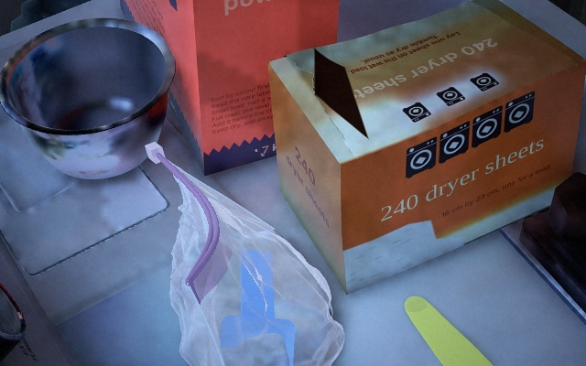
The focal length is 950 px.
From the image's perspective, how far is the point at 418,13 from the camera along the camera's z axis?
83.2cm

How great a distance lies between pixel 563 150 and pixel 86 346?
0.338 metres

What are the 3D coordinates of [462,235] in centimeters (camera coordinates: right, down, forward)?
(11.5, 3.6, 64.2)

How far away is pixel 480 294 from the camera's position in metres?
0.627

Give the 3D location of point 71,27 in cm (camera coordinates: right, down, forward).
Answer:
(-16.7, -11.7, 71.3)

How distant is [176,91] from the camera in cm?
71.1

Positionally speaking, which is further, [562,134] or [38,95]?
[38,95]

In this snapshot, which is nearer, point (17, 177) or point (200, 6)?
point (200, 6)

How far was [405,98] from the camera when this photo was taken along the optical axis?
57.2cm

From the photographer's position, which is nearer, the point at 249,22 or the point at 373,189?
the point at 373,189

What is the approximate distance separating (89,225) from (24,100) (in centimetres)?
11.2

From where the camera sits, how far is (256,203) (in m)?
0.685

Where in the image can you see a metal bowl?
[90,113]

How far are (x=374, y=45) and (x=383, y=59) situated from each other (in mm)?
15

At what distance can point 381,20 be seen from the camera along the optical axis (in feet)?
2.710

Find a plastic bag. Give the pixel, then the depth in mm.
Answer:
[224,315], 476 mm

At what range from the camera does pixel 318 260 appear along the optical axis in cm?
64.8

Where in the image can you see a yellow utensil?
[449,348]

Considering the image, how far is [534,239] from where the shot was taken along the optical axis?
0.630 m
